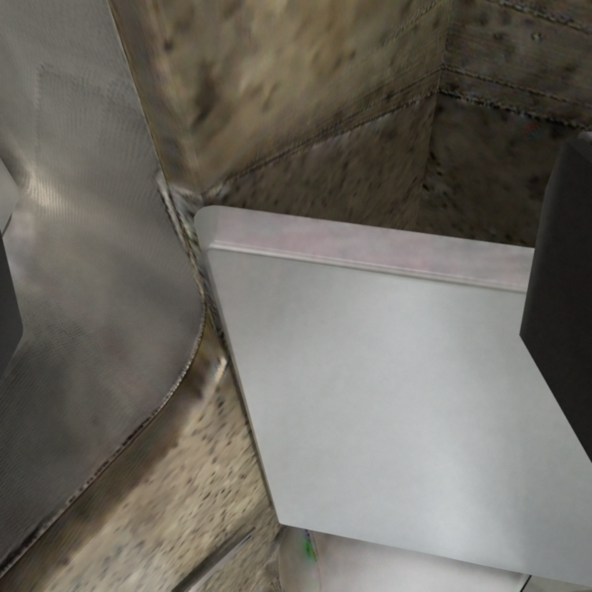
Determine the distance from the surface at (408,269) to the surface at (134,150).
About 10.0 cm.
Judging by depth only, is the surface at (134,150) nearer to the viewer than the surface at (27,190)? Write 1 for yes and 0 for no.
1
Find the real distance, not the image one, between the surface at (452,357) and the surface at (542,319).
It's about 17.4 cm.
